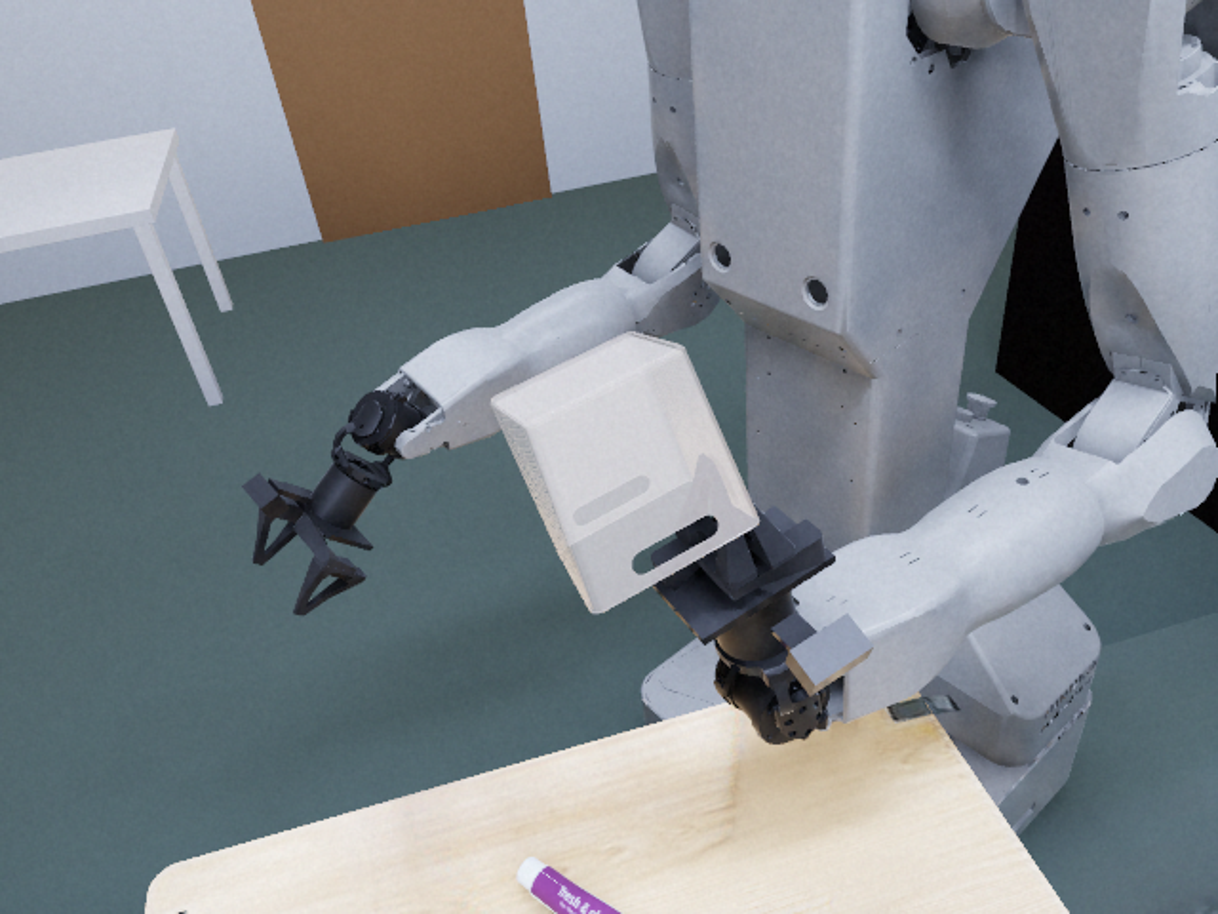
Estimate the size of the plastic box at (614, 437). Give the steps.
Physical span ~ 13.9 cm
Edge pixels: (576, 356), (678, 570)
Span in the image = sqrt((678 - 576)**2 + (570 - 356)**2) = 237 px
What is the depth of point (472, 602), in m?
2.057
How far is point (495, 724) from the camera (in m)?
1.795
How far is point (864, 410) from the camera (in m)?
0.978
